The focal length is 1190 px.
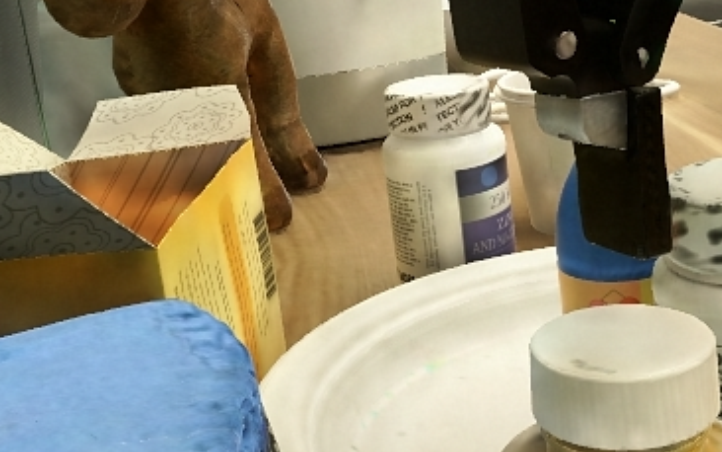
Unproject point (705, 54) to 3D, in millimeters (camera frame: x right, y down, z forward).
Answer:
(244, -122, 841)

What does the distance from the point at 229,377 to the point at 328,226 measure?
1.137 feet

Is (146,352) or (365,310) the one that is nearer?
(146,352)

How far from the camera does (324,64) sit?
680mm

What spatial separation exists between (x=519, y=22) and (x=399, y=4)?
468mm

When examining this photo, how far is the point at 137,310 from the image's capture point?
0.252 m

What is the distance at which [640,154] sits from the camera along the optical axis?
243 millimetres

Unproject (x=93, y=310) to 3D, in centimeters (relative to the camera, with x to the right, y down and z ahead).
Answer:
(-6.9, 2.2, 30.9)

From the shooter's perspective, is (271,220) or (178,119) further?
(271,220)

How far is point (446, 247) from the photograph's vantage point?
43.1 cm

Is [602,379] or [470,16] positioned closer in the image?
[602,379]

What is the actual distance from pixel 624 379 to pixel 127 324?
11.6 cm

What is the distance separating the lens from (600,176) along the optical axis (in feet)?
0.838

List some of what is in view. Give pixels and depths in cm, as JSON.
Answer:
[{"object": "brown plush moose", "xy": [164, 26], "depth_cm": 51.0}]

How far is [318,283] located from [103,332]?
0.837 feet

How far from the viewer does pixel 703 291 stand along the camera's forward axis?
265mm

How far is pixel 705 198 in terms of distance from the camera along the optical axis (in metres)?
0.262

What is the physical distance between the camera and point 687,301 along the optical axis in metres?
0.268
